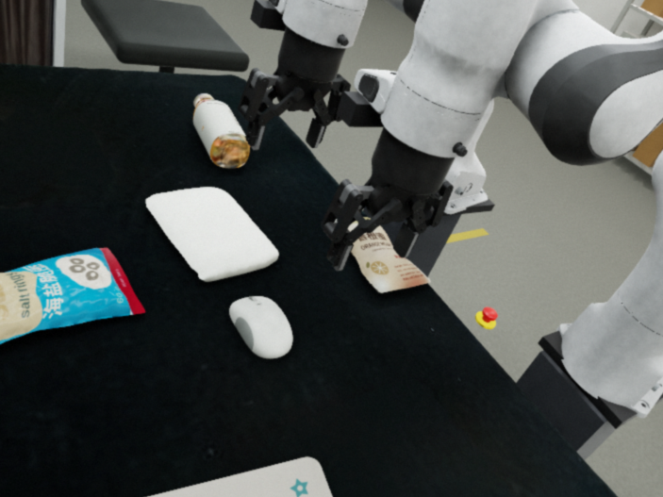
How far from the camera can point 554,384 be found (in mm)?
865

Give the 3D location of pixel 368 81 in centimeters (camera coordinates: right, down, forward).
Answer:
(3.6, -16.0, 53.3)

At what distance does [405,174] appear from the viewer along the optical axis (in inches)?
20.23

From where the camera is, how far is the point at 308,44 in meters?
0.65

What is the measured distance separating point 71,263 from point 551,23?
1.912ft

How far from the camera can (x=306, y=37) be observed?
63.4 cm

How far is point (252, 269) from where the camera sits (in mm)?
815

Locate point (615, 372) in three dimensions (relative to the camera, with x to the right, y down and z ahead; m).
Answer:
(0.420, 0.183, 0.792)

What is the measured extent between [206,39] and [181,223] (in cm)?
134.6

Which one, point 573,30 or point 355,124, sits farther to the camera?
point 355,124

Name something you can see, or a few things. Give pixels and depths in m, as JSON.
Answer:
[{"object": "drink bottle", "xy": [206, 120], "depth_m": 1.003}, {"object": "white flat pouch", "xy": [198, 217], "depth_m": 0.851}, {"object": "white computer mouse", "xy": [271, 321], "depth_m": 0.715}, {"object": "office chair", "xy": [191, 34], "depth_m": 1.959}]

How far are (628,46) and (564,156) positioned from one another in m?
0.09

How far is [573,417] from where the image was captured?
0.84 metres

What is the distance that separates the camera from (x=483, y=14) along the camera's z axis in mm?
417

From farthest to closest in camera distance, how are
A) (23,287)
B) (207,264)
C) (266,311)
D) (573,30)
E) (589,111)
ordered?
(207,264), (266,311), (23,287), (573,30), (589,111)

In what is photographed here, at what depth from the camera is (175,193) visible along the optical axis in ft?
2.89

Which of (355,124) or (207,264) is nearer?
(355,124)

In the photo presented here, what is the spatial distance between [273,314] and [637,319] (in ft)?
1.66
